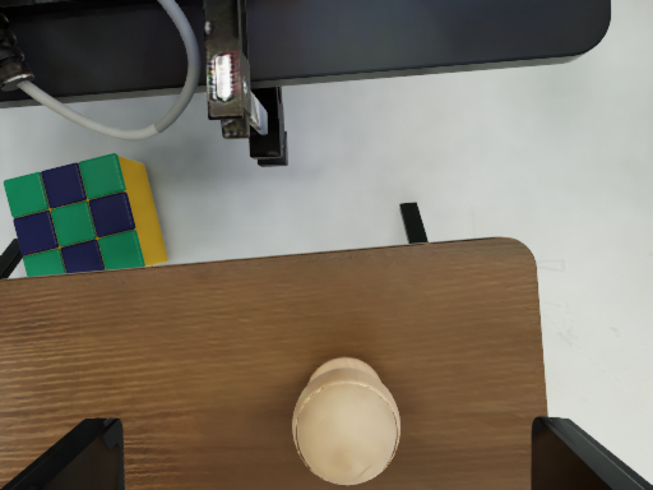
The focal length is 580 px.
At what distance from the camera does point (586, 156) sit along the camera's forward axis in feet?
3.266

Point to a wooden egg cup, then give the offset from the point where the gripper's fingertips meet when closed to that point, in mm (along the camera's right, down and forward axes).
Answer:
(357, 375), offset (14, 13, 121)

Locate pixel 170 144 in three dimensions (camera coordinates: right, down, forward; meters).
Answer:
(-0.271, -0.173, 1.008)

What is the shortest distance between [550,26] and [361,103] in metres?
0.738

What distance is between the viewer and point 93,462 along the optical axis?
107 mm

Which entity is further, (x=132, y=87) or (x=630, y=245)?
(x=630, y=245)

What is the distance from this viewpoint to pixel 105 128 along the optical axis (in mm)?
269

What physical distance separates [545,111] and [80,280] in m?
0.886

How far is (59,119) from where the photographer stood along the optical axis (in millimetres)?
1009

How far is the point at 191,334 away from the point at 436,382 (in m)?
0.132

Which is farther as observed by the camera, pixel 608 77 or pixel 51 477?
pixel 608 77

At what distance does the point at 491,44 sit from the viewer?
0.277 meters

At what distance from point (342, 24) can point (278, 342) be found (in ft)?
0.535

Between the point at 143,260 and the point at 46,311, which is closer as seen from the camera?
the point at 46,311

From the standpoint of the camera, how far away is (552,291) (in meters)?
1.004

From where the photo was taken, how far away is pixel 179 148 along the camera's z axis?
100.7cm

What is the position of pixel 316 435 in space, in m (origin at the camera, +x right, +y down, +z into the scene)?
(-0.004, 0.077, 0.235)

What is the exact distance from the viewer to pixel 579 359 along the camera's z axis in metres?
1.007
